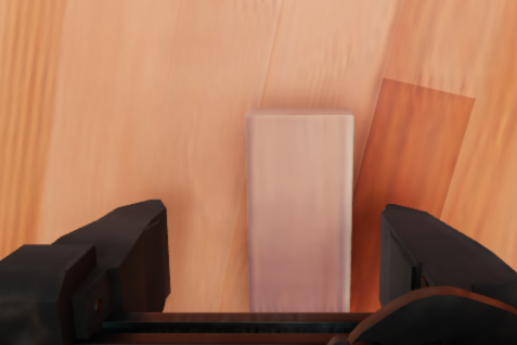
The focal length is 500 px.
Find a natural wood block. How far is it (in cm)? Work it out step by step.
Location: (287, 216)
Edge pixels: (247, 209), (351, 209)
Apparent size = 351 − 247 = 104 px
Real size ≈ 2.9 cm
Depth = focal length × real size ÷ apparent size = 500 × 2.9 ÷ 104 = 13.9 cm
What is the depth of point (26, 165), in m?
0.152
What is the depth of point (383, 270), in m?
0.116
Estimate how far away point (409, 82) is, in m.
0.144
